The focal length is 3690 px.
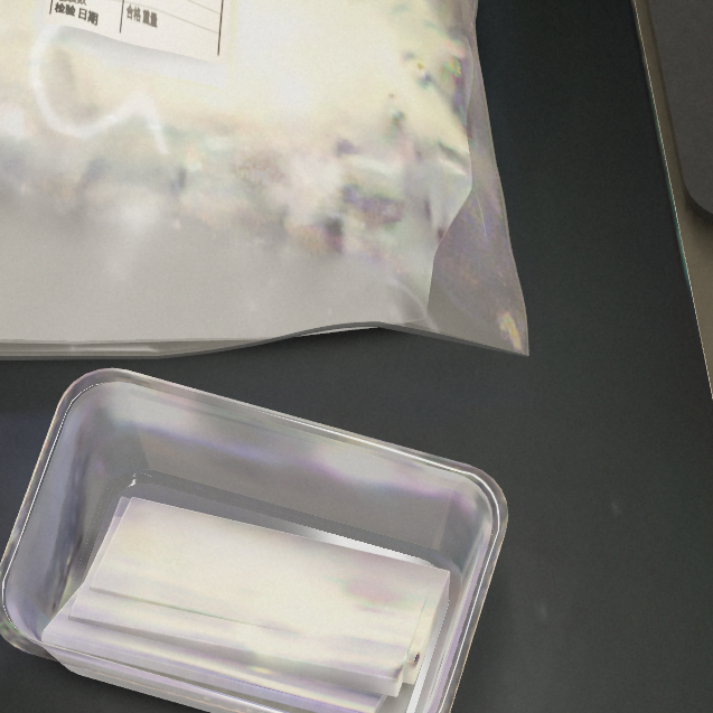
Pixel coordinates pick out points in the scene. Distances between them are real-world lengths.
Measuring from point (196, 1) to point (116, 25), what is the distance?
3.1 centimetres

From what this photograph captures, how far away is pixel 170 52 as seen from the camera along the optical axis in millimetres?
1365

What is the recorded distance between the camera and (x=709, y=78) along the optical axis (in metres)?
2.245

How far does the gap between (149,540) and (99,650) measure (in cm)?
5.7

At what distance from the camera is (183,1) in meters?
1.368

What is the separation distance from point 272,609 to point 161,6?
0.226 metres

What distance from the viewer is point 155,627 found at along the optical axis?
133.8 cm

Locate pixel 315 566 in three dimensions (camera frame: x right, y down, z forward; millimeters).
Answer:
(-15, 78, 1362)

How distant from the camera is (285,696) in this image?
131.6cm

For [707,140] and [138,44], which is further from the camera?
[707,140]

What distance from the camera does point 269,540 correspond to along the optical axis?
1372 mm

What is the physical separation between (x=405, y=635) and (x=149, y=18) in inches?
9.69

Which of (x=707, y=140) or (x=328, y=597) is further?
(x=707, y=140)

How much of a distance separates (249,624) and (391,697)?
6.1 centimetres

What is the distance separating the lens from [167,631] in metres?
1.336

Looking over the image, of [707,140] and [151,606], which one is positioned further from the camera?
[707,140]

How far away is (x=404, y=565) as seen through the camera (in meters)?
1.365

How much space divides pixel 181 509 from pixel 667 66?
0.934 metres

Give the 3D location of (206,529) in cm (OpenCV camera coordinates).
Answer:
(-5.6, 6.5, 137.4)

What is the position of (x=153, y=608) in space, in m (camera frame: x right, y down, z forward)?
(-0.074, 0.092, 1.346)

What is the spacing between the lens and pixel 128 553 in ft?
4.472
